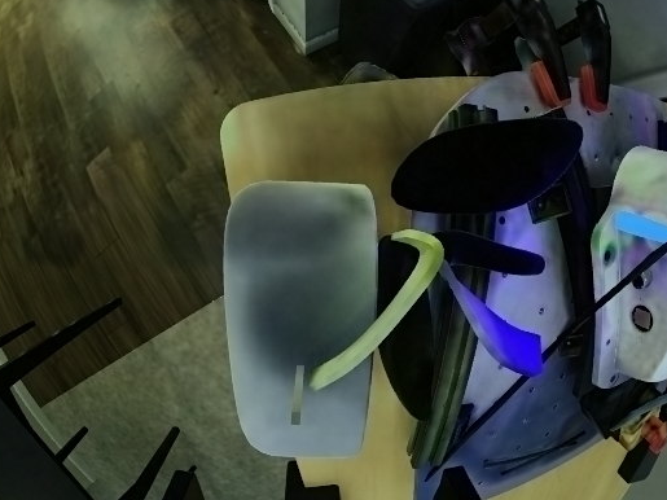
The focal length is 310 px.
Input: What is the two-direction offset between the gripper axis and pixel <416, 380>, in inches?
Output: Move 1.4in to the right and 1.3in up.
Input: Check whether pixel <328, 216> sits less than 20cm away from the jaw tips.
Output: yes
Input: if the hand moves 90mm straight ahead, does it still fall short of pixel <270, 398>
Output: no
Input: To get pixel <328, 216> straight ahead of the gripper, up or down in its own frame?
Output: It's up.
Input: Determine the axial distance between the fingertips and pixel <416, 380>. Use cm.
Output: 1.4cm along the approach axis.
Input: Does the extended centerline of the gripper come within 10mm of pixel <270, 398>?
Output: no
